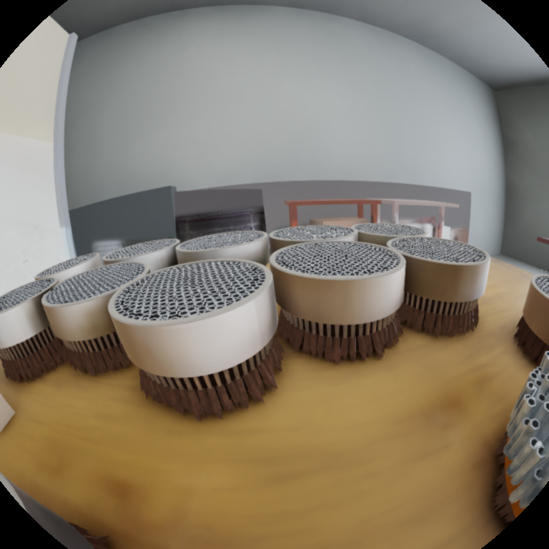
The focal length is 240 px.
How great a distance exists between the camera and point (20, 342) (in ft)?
0.304

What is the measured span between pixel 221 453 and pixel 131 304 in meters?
0.080

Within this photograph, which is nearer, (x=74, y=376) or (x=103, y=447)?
(x=103, y=447)

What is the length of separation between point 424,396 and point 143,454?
0.140 meters

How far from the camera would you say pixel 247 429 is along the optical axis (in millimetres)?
92

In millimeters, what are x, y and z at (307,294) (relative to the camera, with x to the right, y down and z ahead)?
(17, 11, 125)

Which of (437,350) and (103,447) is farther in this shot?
(437,350)

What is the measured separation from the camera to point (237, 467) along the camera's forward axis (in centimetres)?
7.3

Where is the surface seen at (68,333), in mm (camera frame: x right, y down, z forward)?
(-129, 37, 106)

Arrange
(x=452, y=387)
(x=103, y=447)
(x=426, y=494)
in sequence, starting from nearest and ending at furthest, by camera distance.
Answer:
(x=426, y=494)
(x=103, y=447)
(x=452, y=387)

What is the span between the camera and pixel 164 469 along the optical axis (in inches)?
2.68

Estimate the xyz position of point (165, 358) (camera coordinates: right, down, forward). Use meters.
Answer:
(-0.044, 0.034, 0.084)

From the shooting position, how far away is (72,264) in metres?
0.200

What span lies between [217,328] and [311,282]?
0.183ft

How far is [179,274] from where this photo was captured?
14.0 cm

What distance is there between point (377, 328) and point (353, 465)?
0.084 m

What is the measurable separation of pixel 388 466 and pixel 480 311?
0.573 feet

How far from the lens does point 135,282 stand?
0.133 metres

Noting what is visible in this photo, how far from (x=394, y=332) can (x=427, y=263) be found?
0.164 feet

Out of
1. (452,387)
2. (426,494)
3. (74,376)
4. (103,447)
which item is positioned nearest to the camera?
(426,494)

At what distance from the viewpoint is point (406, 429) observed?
0.079 meters

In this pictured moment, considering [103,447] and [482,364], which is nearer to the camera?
[103,447]

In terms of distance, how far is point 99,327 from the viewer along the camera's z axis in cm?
11.4
